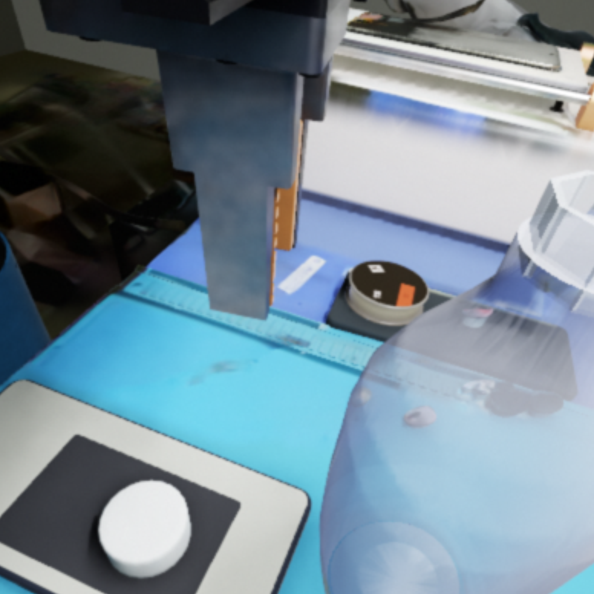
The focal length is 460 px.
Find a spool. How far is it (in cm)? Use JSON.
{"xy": [374, 297], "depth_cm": 26.8}
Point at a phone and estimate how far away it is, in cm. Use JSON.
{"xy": [13, 493], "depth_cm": 17.9}
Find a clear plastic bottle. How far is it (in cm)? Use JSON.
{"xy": [424, 476], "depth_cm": 8.5}
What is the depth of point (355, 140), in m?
0.34
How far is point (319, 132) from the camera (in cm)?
34.7
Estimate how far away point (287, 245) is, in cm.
14.2
